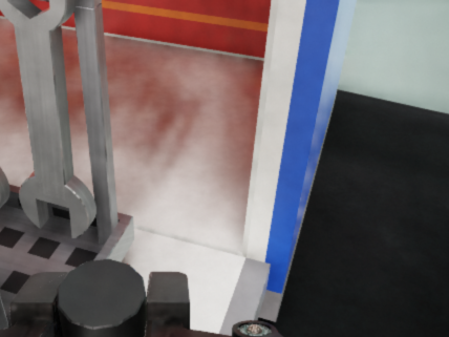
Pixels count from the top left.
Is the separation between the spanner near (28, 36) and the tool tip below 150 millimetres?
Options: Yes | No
Yes
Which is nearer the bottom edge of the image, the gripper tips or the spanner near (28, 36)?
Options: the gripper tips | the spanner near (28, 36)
the gripper tips
